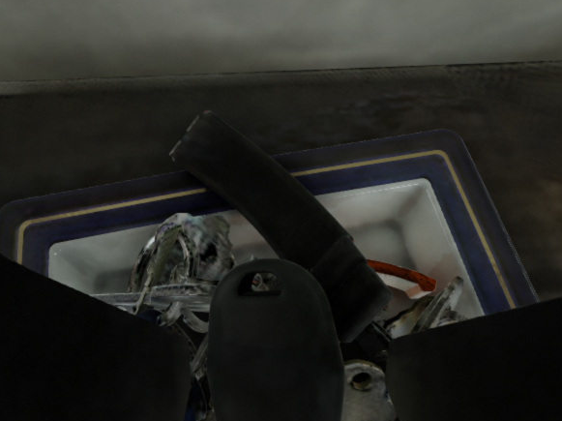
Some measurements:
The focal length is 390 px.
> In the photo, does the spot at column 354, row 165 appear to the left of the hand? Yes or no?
No.
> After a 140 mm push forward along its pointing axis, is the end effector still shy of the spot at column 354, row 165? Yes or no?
No.
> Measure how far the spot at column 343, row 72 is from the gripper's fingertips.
Close to 14.3 cm.
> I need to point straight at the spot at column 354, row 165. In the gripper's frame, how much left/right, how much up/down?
Go 2.8 cm right and 2.8 cm up.
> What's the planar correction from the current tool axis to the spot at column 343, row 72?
Shift 3.6 cm right and 5.9 cm up.
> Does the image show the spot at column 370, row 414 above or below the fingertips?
The spot at column 370, row 414 appears below the fingertips in the image.
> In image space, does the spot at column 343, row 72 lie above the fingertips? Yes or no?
Yes.
